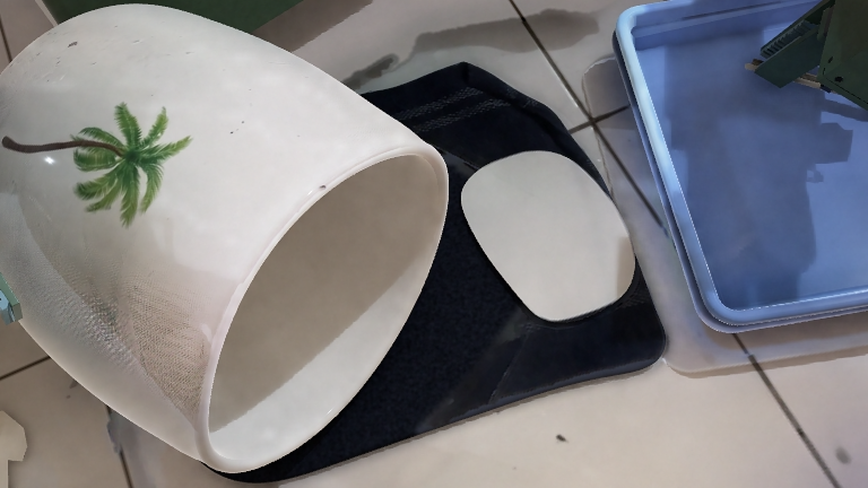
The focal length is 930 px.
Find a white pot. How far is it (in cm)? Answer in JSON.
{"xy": [200, 310], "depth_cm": 43.1}
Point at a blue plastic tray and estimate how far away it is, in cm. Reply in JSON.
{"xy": [676, 233], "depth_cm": 61.8}
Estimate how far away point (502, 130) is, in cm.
70.3
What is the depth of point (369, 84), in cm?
74.4
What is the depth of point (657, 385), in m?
0.610
